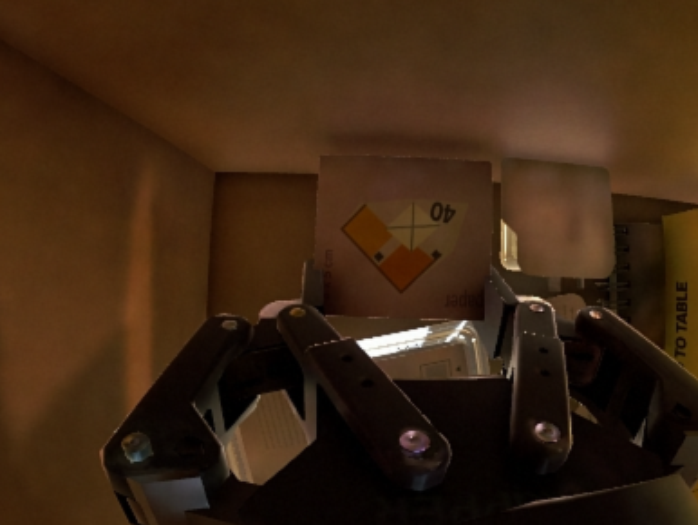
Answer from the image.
1. Estimate depth: the spot at pixel [196, 67].
101 millimeters
2. For this image, determine the depth of the pale pink box located at [371, 236].
152 millimeters
3. Which of these two is further from the camera: the spot at pixel [136, 105], the spot at pixel [644, 372]?
The spot at pixel [136, 105]
4. Which is closest to the camera between the spot at pixel [597, 286] and the spot at pixel [4, 17]?
The spot at pixel [4, 17]
5. Where along the depth axis is the spot at pixel [28, 107], counting from the camera?
86 millimeters
6. Length of the straight line joining the pale pink box located at [371, 236] and the spot at pixel [136, 105]?
88 millimeters
7. distance from camera to the spot at pixel [26, 306]?
92 millimeters
8. How much is the distance from the spot at pixel [4, 17] to the spot at pixel [644, 372]?
170 millimeters
